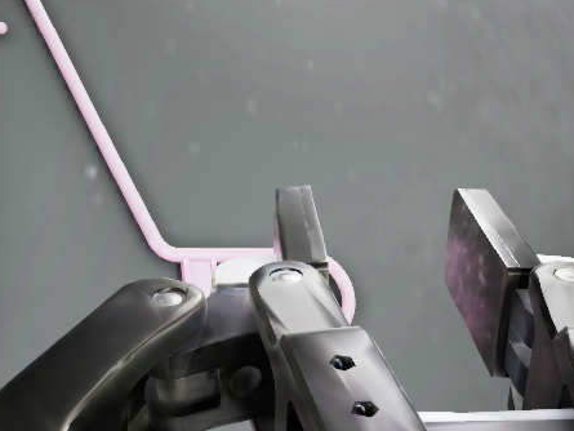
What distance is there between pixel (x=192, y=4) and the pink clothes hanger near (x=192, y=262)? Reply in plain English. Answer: The real-world distance between pixel (x=192, y=4) and the pink clothes hanger near (x=192, y=262) is approximately 172 mm.
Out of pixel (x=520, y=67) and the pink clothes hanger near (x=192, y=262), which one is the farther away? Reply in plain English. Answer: Between pixel (x=520, y=67) and the pink clothes hanger near (x=192, y=262), the greater distance from the camera belongs to pixel (x=520, y=67).
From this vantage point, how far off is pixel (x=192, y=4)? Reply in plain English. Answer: From the viewpoint of this photo, pixel (x=192, y=4) is 506 mm away.
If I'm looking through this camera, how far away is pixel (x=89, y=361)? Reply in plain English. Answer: Relative to the camera, pixel (x=89, y=361) sits at a depth of 106 mm.
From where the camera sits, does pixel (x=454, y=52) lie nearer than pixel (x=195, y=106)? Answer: No.
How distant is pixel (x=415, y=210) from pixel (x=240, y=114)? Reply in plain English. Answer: The 3D distance between pixel (x=240, y=114) and pixel (x=415, y=210) comes to 119 mm.
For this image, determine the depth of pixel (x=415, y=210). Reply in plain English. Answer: Looking through the camera, pixel (x=415, y=210) is about 501 mm away.
